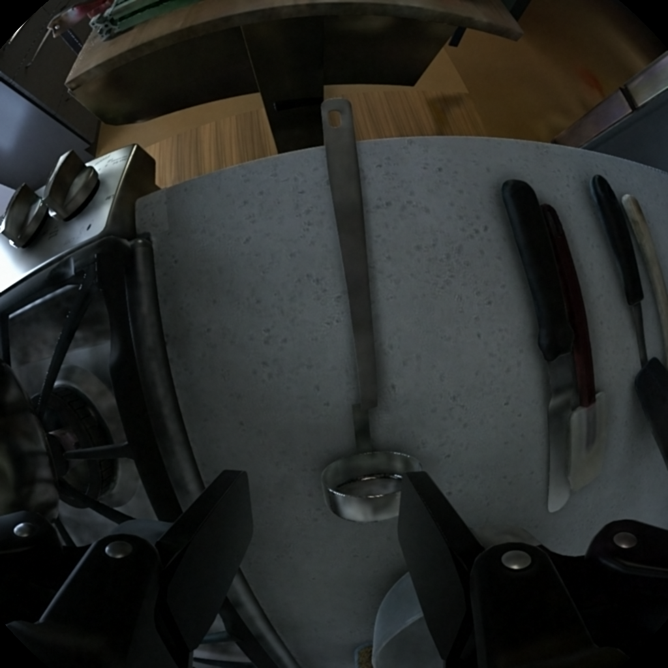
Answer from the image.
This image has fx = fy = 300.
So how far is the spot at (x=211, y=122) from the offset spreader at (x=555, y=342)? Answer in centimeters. 147.7
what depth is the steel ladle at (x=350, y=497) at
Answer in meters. 0.134
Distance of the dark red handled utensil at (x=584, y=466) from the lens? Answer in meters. 0.188
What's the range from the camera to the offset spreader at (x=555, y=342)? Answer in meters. 0.172
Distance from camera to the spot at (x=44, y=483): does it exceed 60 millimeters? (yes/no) Yes
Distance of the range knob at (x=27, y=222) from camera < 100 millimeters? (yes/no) No
